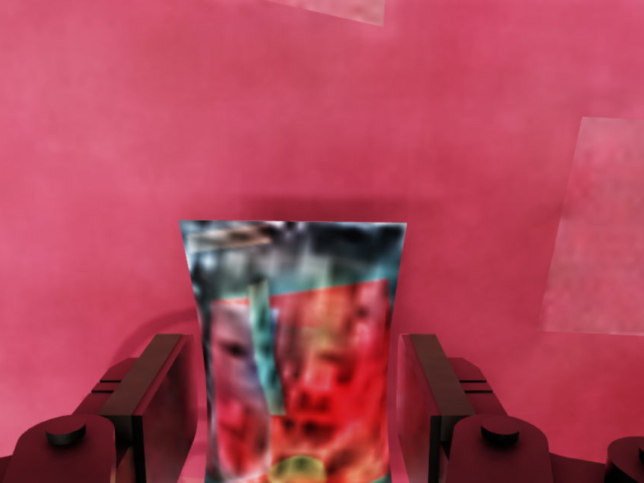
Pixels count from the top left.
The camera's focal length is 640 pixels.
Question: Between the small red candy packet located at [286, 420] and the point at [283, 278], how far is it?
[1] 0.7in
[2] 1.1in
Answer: [2]

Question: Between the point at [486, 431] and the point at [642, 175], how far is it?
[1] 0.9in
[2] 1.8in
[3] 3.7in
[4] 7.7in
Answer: [3]

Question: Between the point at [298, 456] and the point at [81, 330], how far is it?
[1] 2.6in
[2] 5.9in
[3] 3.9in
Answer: [1]

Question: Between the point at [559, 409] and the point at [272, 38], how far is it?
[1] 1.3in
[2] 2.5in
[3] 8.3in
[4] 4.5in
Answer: [4]

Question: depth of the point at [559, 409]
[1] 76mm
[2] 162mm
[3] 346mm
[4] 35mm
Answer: [2]

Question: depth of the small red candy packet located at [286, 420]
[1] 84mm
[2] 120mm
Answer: [2]

